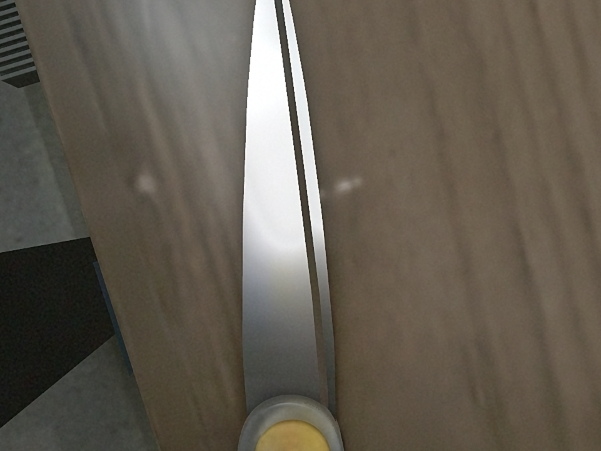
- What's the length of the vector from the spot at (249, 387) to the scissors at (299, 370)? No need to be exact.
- 1 cm
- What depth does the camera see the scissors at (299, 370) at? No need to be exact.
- 11 cm
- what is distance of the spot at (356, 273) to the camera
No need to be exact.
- 12 cm
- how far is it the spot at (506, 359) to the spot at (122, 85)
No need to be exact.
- 9 cm
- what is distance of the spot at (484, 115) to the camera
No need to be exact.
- 12 cm
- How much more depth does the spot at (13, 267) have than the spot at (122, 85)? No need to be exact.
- 47 cm
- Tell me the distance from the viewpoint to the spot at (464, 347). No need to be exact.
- 12 cm
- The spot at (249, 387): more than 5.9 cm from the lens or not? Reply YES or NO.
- YES
